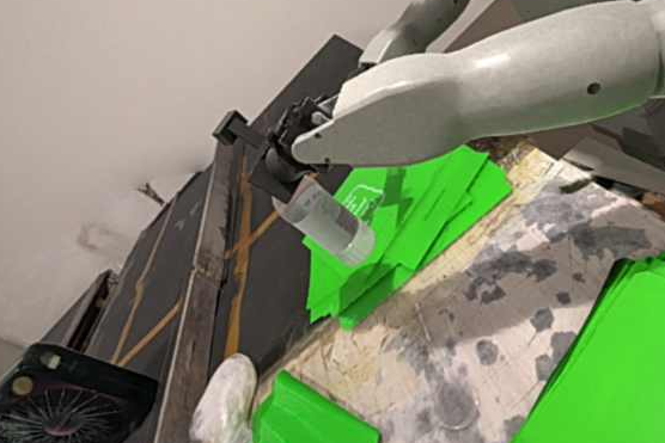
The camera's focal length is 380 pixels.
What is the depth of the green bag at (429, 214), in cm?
82.9
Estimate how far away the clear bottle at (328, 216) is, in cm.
65.0
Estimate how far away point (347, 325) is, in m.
0.770
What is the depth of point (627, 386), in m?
0.385
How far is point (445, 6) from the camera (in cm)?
81.2
